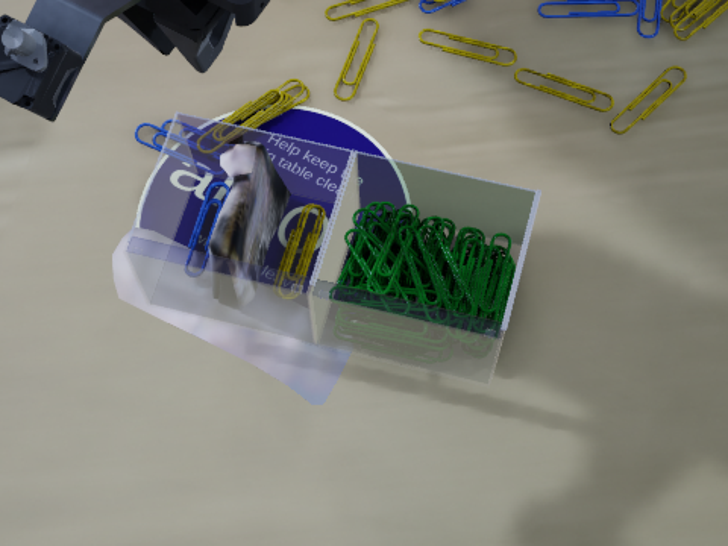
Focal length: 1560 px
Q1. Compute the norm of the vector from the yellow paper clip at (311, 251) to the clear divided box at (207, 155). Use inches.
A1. 2.6

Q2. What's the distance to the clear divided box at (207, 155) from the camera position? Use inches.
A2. 28.5

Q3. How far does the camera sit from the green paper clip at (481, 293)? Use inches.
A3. 27.2

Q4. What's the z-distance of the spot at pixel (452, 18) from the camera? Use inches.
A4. 30.7

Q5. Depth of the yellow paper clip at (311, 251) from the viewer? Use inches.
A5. 28.2

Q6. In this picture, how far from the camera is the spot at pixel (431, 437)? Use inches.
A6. 26.8

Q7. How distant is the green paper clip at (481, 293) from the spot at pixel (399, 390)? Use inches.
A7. 2.2

